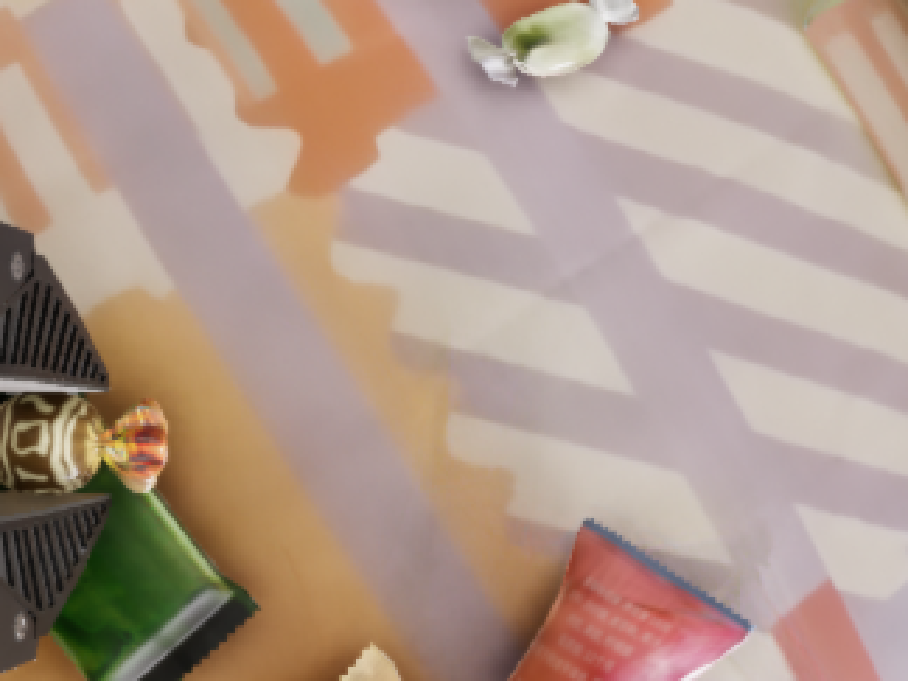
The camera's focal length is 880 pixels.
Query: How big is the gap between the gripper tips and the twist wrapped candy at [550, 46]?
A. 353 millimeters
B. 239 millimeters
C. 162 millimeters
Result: C
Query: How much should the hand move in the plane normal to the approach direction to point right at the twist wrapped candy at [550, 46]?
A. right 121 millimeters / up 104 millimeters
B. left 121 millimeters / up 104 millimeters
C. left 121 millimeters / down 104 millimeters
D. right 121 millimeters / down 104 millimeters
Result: A
